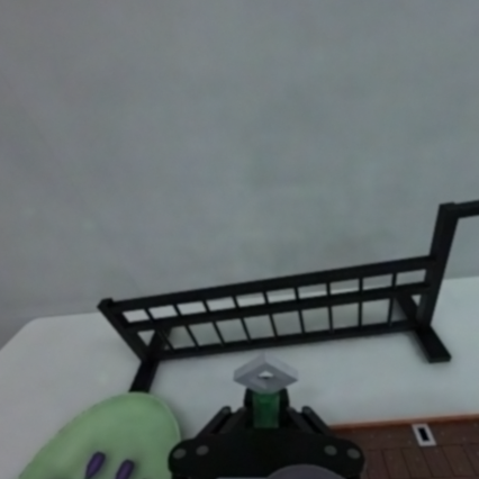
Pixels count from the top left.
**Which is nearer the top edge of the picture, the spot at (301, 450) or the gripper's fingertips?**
the gripper's fingertips

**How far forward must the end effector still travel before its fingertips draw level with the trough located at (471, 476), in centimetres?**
about 4.0 centimetres

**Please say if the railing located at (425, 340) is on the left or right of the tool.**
right

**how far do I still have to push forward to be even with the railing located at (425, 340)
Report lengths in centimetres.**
about 16.0 centimetres

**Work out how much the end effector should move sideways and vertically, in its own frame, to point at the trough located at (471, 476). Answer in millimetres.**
175 millimetres right / 81 millimetres down

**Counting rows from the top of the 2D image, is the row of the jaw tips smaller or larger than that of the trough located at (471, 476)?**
smaller

